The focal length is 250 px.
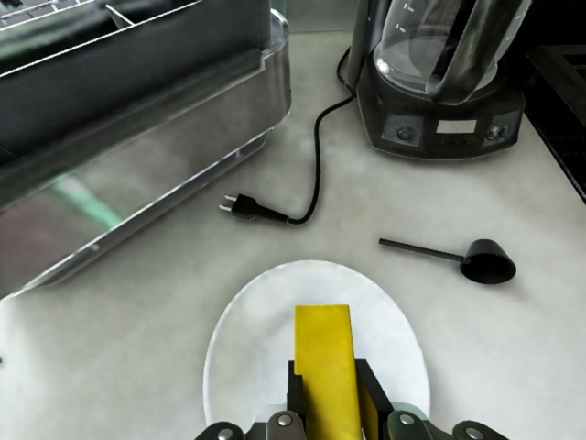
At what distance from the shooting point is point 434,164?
27.6cm

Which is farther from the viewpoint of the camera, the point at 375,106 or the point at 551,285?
the point at 375,106

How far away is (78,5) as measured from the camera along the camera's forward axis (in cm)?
13.7

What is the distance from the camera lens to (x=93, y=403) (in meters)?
0.179

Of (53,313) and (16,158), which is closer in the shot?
(16,158)

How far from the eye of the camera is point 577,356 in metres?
0.183

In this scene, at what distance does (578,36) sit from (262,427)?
561 millimetres

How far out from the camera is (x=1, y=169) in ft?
0.399

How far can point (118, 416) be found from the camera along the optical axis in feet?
0.574

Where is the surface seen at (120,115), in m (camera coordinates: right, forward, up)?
(-0.096, 0.139, 0.058)

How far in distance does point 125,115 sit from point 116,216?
0.072 metres

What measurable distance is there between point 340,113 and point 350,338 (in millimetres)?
283

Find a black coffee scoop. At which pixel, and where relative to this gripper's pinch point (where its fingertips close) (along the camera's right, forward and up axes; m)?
(491, 270), offset (0.149, 0.083, 0.040)

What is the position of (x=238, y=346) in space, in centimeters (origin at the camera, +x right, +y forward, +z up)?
(-3.8, 17.5, -8.9)

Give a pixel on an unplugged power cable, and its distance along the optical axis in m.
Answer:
[244, 208], 0.239 m

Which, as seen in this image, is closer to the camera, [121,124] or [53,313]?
[121,124]

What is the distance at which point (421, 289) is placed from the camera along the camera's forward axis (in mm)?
211

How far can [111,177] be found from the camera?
0.154 meters

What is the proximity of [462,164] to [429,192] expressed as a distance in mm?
59
